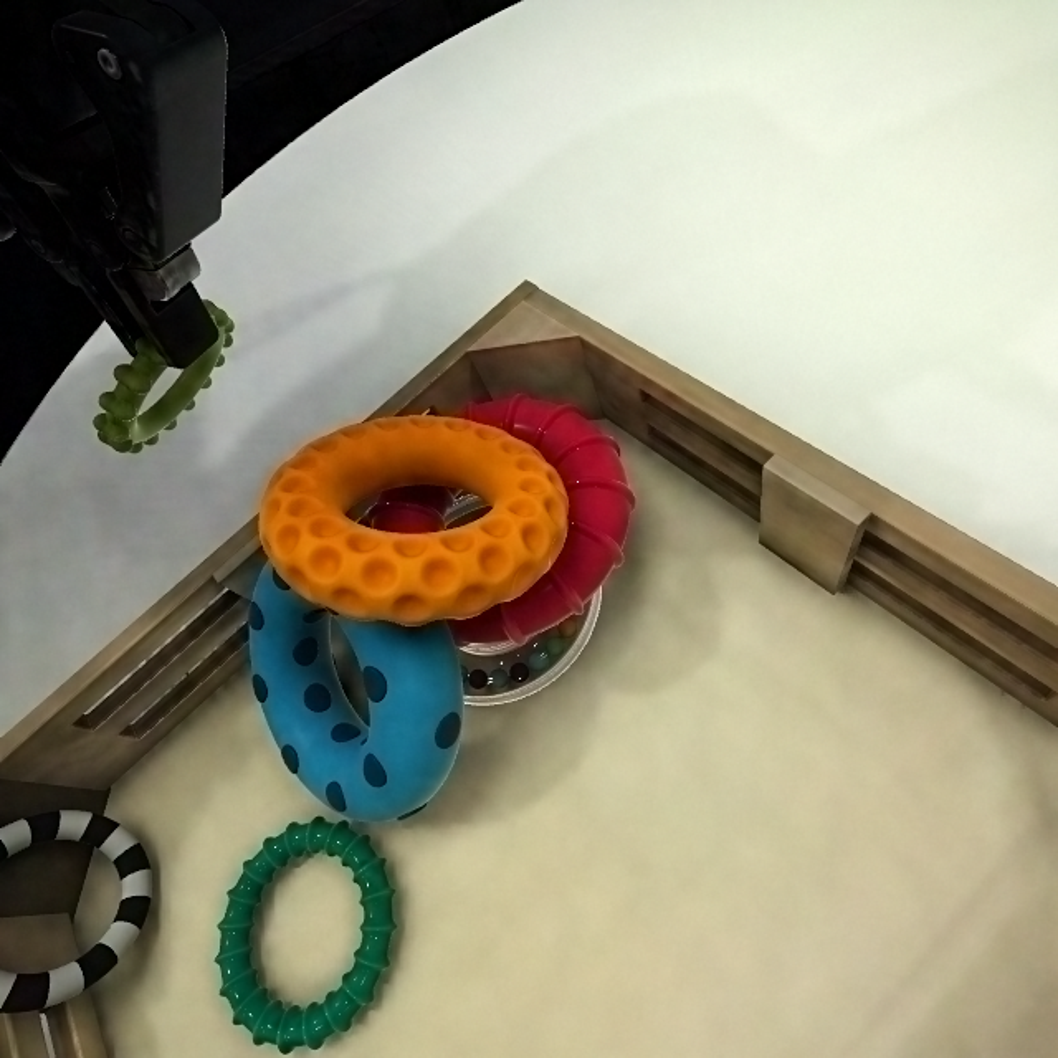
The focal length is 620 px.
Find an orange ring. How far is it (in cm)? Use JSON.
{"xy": [422, 453], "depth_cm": 20.0}
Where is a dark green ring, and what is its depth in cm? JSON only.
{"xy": [275, 853], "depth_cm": 21.1}
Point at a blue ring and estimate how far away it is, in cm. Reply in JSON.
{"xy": [424, 683], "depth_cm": 16.8}
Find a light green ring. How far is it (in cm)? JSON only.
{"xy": [146, 366], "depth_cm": 21.3}
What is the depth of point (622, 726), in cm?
20.8
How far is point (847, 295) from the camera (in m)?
0.265
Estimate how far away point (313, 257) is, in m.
0.398
